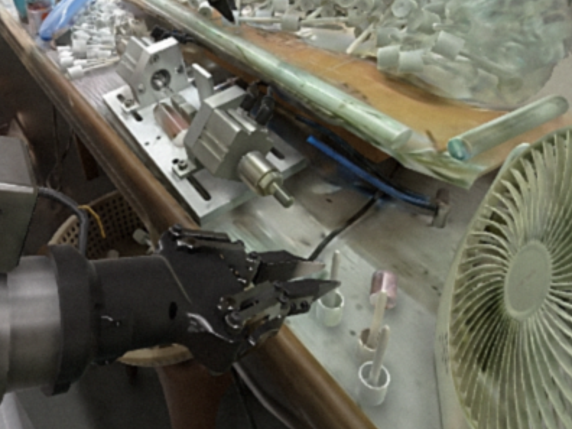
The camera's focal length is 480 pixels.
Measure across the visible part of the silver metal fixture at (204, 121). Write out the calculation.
Real size ~ 14.0 cm
Edges: (151, 164), (251, 85)
Size in the image = sqrt((251 - 151)**2 + (164 - 85)**2) = 127 px
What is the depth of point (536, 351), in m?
0.21
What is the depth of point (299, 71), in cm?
46.8
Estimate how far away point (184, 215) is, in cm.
47.3
